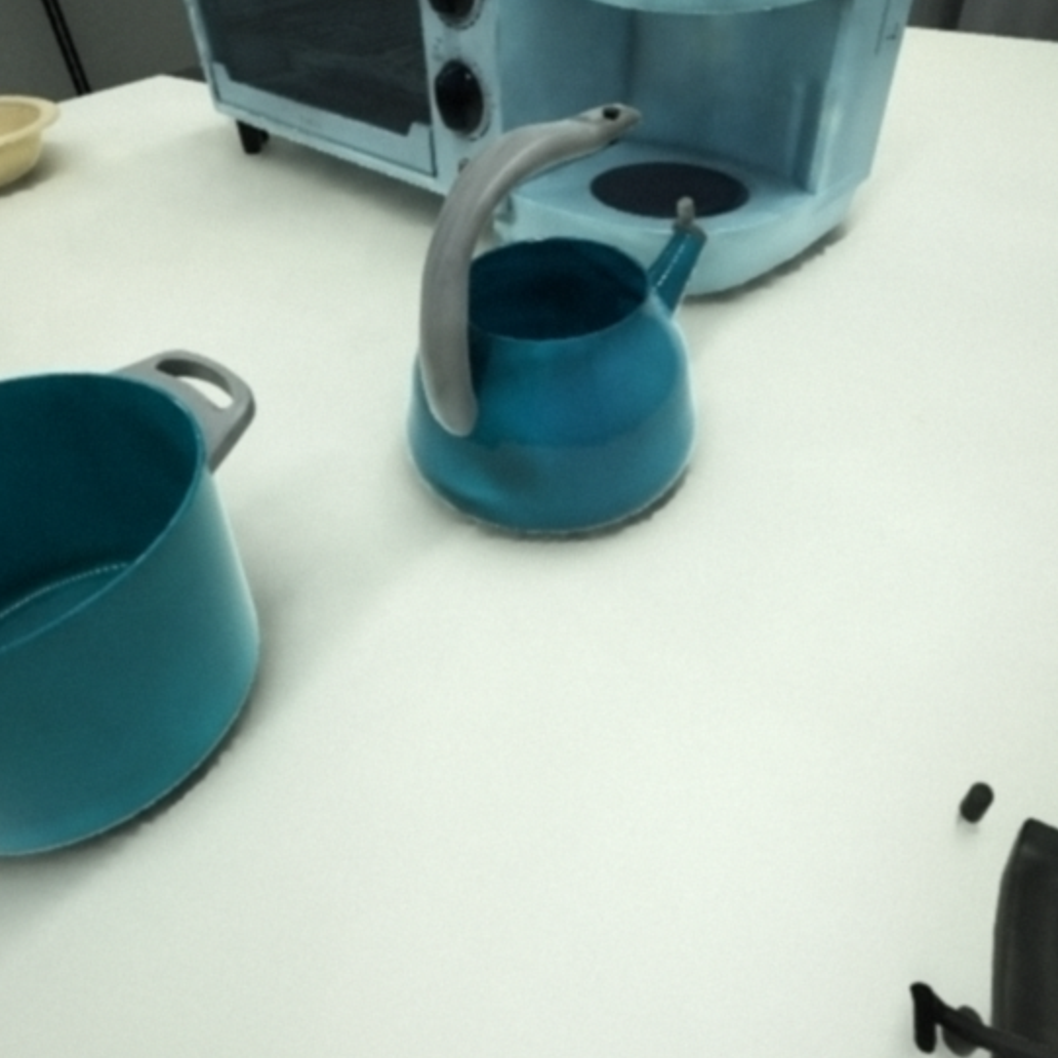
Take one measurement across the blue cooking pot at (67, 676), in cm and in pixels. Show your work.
Physical size ≈ 13.2 cm
Opposite edges: (72, 372), (72, 843)
Apparent size = 843 - 372 = 471 px
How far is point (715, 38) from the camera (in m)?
0.434
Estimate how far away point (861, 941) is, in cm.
18.7
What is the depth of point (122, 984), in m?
0.186
